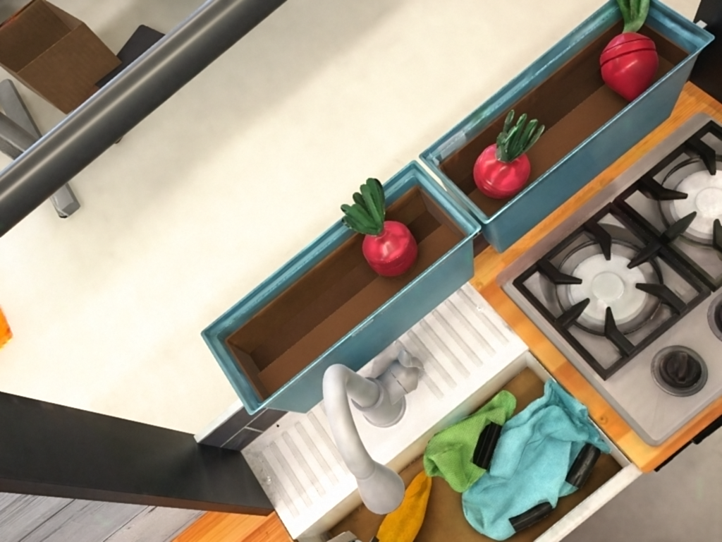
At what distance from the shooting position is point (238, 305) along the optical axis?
601 mm

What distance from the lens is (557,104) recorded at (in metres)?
0.650

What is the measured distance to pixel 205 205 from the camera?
1.572 meters

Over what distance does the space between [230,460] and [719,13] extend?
673 millimetres

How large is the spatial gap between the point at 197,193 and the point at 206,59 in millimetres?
1371

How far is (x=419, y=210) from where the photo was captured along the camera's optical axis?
0.644 metres

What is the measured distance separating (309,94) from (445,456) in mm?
1155

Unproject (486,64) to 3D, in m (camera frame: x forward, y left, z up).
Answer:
(1.488, -0.295, 0.486)

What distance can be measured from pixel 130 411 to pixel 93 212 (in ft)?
1.828

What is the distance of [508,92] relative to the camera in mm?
609

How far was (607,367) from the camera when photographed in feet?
2.079

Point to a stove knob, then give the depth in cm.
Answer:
(682, 370), 59.4 cm

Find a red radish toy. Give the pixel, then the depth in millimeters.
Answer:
[388,236], 578 millimeters

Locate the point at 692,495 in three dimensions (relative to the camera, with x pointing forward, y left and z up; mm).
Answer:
(1080, -566, -383)

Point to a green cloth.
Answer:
(469, 452)

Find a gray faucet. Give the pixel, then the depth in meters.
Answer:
(379, 495), 0.513 meters

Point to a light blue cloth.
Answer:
(537, 456)

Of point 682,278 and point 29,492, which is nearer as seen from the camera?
point 29,492

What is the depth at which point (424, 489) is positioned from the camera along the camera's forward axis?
72.7 cm

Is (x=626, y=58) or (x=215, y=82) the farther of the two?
(x=215, y=82)

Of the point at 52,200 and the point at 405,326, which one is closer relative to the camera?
the point at 405,326

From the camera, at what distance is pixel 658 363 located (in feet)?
2.031
